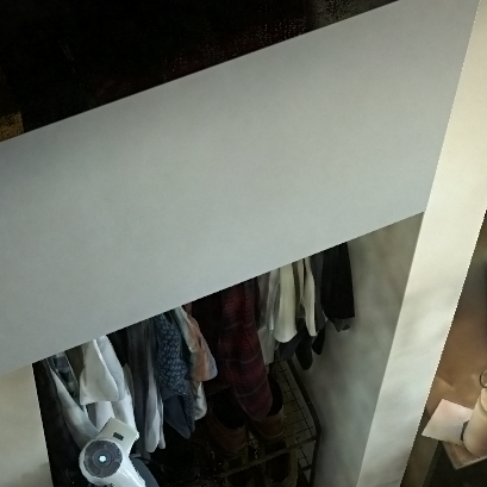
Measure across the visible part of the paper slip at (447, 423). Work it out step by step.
True size: about 9.6 cm
Edges: (443, 441), (453, 403)
Size in pixels = sqrt((453 - 443)^2 + (441 - 403)^2) = 39 px
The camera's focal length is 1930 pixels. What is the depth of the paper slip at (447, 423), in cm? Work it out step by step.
Distance = focal length * true size / size in pixels = 1930 * 9.6 / 39 = 475.1 cm
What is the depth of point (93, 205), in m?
2.671
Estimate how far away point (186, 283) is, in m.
3.046
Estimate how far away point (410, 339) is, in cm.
377.5
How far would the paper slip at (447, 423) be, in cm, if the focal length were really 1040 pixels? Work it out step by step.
Distance = focal length * true size / size in pixels = 1040 * 9.6 / 39 = 256.0 cm
